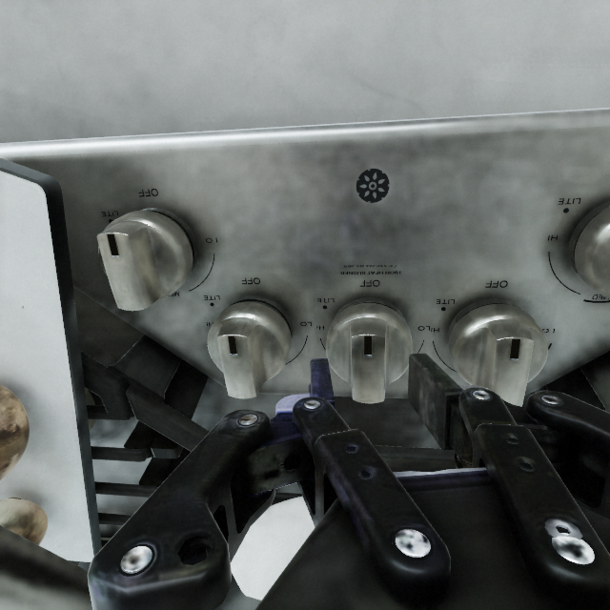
Range to the hob grate at pixel (139, 372) (centimetres)? Roughly is fine. Reply in plain English.
About 23cm from the camera.
How far does the spot at (308, 117) sit from the hob grate at pixel (139, 372) (centimetres)? Roughly is fine. Reply in plain English.
Estimated: 16cm.
Where along the depth axis is the stove knob at pixel (374, 335), counting from the camera (centimetres)? Roughly is fine. Reply in plain English.
The stove knob at pixel (374, 335) sits about 18cm away.
How far away does the spot at (377, 184) sit from the point where this was shot (centimetres)? Roughly is fine. Reply in plain English.
That's 19cm.
Can you tell me which is farther away, the spot at (312, 353) or the spot at (442, 232)? Reply in plain English.
I think the spot at (312, 353).
